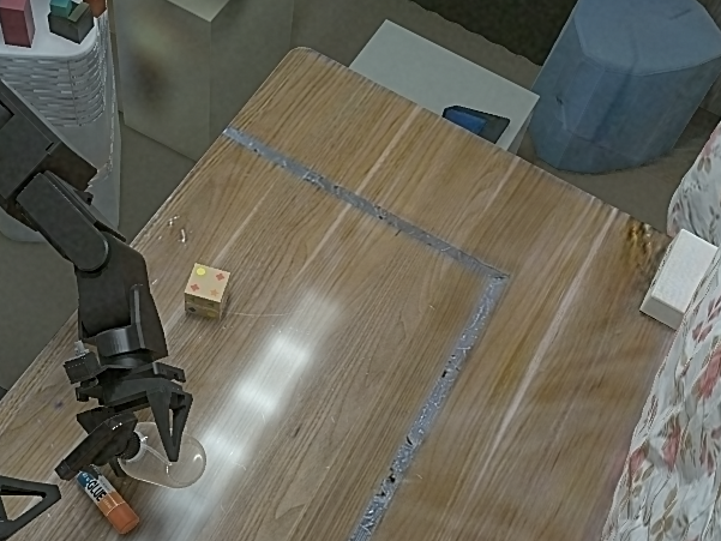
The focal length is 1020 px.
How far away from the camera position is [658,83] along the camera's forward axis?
2482 mm

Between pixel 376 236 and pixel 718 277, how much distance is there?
0.54 metres

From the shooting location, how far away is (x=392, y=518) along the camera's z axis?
1249 millimetres

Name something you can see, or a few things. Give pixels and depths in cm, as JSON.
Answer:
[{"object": "cube", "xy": [212, 290], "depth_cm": 133.5}, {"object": "blue bin", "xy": [644, 83], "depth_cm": 246.4}]

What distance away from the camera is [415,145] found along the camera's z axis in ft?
5.18

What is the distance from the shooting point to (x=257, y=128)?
155.1 centimetres

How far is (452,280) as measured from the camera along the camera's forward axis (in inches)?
57.29

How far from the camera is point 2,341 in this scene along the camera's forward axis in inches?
88.82

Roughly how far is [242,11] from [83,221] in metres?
1.28

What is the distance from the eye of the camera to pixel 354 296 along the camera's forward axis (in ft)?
4.65

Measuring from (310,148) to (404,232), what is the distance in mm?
195

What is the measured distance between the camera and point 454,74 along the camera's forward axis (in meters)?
2.45

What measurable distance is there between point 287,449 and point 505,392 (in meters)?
0.31

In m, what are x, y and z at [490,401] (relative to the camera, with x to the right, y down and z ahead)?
(0.175, 0.176, 1.358)

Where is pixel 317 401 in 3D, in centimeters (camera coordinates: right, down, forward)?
(-5.6, 17.1, 132.3)
